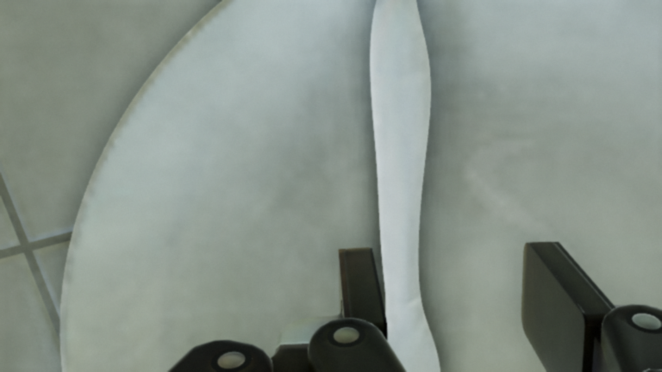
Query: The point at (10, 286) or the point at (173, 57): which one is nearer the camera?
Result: the point at (173, 57)
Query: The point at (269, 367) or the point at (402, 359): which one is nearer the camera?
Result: the point at (269, 367)
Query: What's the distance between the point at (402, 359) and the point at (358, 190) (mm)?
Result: roughly 46 mm
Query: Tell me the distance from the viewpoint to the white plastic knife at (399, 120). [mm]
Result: roughly 171 mm
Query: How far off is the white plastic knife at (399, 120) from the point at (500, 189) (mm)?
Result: roughly 40 mm
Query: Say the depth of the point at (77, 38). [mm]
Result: roughly 184 mm
